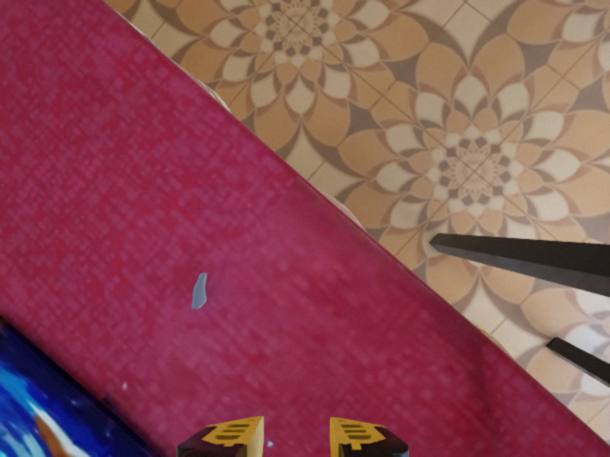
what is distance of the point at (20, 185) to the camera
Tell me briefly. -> The depth is 26.5 cm.
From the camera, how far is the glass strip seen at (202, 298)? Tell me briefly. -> 24.0 cm or so.
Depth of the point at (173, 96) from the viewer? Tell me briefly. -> 24.8 cm.
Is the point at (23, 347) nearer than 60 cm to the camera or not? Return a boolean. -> true
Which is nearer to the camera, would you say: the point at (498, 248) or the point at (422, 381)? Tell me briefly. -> The point at (422, 381) sits closer.
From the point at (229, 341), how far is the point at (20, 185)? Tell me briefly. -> Looks like 21.9 cm.
